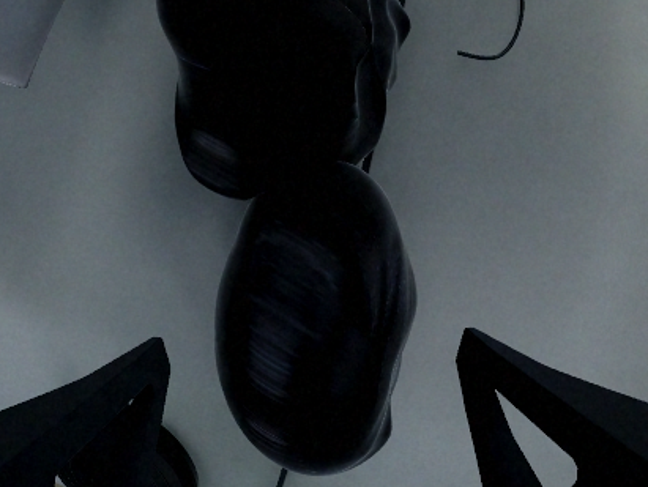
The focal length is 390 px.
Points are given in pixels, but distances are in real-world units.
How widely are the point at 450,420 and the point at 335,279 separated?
0.16m

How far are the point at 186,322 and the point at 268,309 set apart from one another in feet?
0.36

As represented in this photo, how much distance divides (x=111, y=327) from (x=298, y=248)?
0.15m

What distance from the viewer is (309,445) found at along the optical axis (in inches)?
4.31

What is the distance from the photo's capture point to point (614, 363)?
0.21 m

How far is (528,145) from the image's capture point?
186 millimetres

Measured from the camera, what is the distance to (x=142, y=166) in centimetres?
18.2

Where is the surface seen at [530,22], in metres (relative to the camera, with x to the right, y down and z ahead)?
(0.120, -0.121, 0.174)

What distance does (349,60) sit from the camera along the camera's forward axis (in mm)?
108

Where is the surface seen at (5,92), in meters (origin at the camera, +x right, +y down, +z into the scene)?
(-0.200, -0.087, 0.171)

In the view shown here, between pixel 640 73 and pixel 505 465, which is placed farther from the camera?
pixel 640 73

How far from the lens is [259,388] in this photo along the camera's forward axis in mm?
107

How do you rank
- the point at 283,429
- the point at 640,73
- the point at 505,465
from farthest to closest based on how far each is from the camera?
the point at 640,73, the point at 283,429, the point at 505,465

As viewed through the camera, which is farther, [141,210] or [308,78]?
[141,210]

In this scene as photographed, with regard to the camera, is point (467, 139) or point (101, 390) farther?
point (467, 139)

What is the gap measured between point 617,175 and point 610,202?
0.057 feet

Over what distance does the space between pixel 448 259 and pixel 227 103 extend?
137 mm

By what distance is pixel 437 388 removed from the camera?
8.13 inches

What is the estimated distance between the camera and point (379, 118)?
0.14 metres

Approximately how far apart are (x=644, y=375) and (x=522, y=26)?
0.867ft

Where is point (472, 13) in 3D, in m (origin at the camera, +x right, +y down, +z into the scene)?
(0.082, -0.121, 0.173)

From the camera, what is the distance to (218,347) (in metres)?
0.12

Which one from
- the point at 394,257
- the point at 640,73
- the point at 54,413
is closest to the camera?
the point at 54,413
